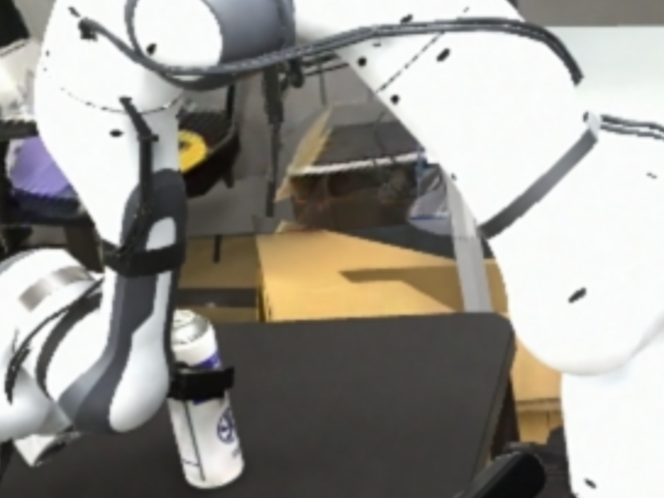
Give the depth of the spot at (484, 89) relative to the camera. -> 4.0 feet
Report the depth value at the spot at (430, 482). -> 5.8 feet
Tell me how far into the scene the spot at (643, 262) sits, measured from the camera. -> 3.9 feet
i need the depth for the spot at (435, 472) -> 5.9 feet
need distance the spot at (643, 262) to the spot at (484, 89) -> 0.5 feet
Not the pixel distance, the real one: how far is the spot at (499, 184) from the spot at (435, 472)? -> 2.0 feet
Which is the more distant of the spot at (499, 184) and the spot at (115, 399)? -> The spot at (115, 399)
i need the depth for the spot at (535, 67) -> 4.0 feet
